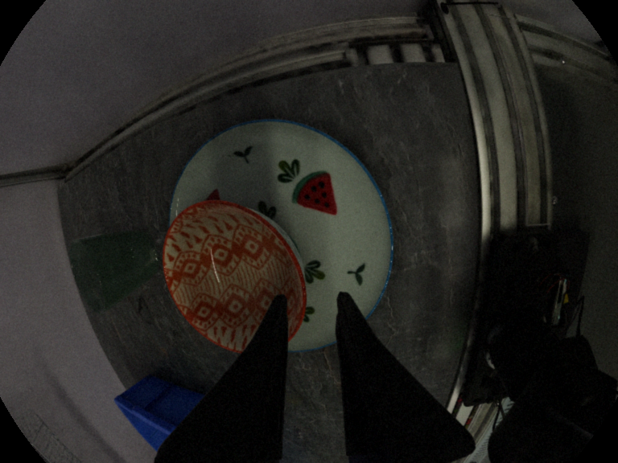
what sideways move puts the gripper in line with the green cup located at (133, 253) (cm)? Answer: About 18.4cm left, I think.
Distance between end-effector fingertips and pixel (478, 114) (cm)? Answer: Approximately 19.5cm.
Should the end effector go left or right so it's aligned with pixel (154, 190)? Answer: Left!
